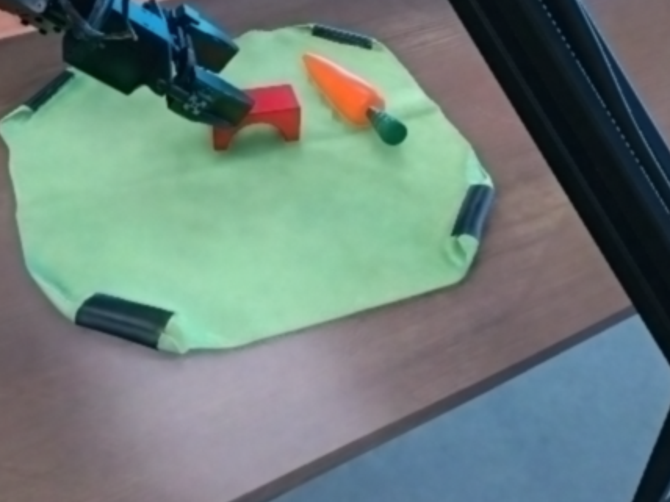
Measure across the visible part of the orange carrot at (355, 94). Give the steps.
True span: about 2.9 cm
Endpoints: (338, 112), (367, 83)
Span in pixels = sqrt((367 - 338)^2 + (112 - 83)^2) = 41 px
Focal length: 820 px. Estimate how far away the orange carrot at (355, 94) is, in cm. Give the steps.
Depth = focal length * true span / span in pixels = 820 * 2.9 / 41 = 58.0 cm
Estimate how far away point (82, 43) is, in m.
0.478
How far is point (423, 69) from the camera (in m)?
0.637
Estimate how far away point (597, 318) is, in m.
0.455
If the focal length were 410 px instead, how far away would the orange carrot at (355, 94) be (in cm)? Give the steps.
Depth = focal length * true span / span in pixels = 410 * 2.9 / 41 = 29.0 cm
